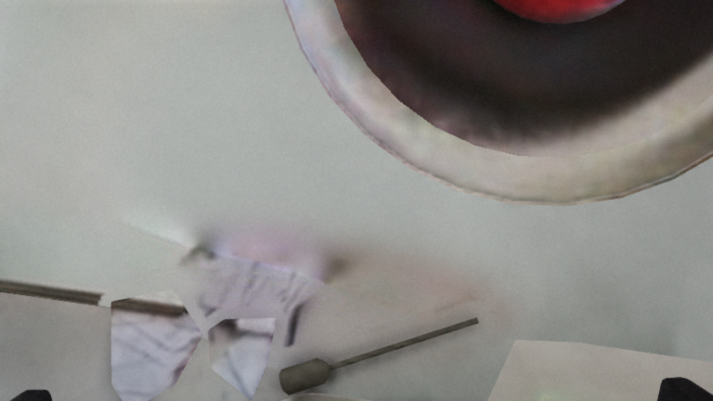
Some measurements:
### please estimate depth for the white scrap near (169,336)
0.451 metres.

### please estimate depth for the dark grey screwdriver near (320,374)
0.436 metres.

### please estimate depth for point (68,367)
0.456 metres.

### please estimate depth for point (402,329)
0.446 metres.

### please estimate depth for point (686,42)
0.193 metres.

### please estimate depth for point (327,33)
0.196 metres.

